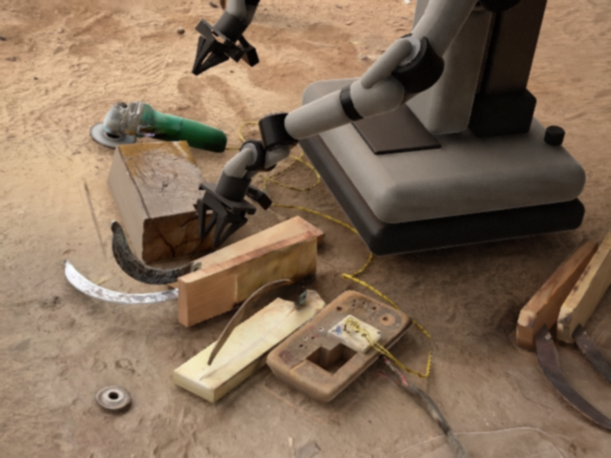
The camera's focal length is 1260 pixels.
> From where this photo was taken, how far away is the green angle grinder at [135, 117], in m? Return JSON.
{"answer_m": 2.76}
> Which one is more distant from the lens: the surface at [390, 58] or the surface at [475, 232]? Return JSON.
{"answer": "surface at [475, 232]"}
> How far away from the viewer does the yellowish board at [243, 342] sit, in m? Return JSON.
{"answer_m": 2.26}
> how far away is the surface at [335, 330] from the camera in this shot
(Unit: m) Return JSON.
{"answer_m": 2.28}
